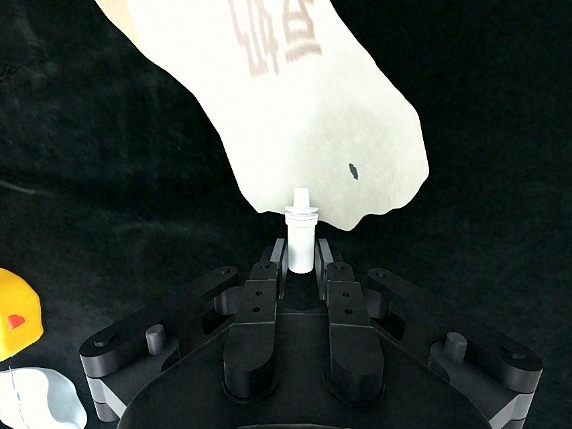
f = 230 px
Pixel (263, 13) and the white computer mouse at (48, 396) are 0.377 m apart.
The distance between the camera and the tape measure at (11, 316) comes out to 0.210 m.
Between the white spouted pouch at (345, 132) and the tape measure at (11, 316), the distance is 0.315 m.
The white computer mouse at (48, 396) sits 0.237 m from the camera.
Between pixel (312, 323) and the white spouted pouch at (345, 132), the one closer to the camera is pixel (312, 323).
